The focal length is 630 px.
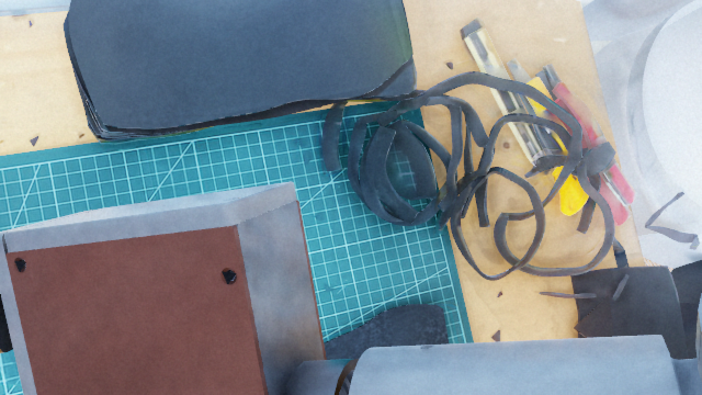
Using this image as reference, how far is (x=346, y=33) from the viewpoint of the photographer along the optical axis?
48.5 centimetres

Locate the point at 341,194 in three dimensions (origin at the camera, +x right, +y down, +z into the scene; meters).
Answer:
(-0.007, -0.002, 0.507)

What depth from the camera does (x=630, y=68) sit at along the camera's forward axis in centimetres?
62.6

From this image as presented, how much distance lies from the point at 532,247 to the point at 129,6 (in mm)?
358

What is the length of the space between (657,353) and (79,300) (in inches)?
6.04

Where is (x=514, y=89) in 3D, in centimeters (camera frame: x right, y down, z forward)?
(14.0, -9.2, 54.0)

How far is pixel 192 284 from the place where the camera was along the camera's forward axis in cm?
16.9

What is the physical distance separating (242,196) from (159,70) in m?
0.301

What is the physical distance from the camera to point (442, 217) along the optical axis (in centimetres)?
51.9

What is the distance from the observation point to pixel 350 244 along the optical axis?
1.652 ft

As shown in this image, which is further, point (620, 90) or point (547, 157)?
point (620, 90)

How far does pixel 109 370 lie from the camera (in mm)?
182

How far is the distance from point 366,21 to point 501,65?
134 millimetres

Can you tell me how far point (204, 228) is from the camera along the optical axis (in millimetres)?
165

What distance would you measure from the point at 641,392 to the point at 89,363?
0.147 meters

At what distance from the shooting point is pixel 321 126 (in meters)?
0.511

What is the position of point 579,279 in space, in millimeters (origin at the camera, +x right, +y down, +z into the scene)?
(199, 71, 553)

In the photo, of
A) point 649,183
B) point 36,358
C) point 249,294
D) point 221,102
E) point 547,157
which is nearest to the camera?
point 249,294

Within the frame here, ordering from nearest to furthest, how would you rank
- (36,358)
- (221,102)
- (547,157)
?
(36,358), (221,102), (547,157)

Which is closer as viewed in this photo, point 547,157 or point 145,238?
point 145,238

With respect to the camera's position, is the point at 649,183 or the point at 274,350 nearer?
the point at 274,350

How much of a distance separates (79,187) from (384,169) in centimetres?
22.1

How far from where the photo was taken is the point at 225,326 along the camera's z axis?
0.168 meters
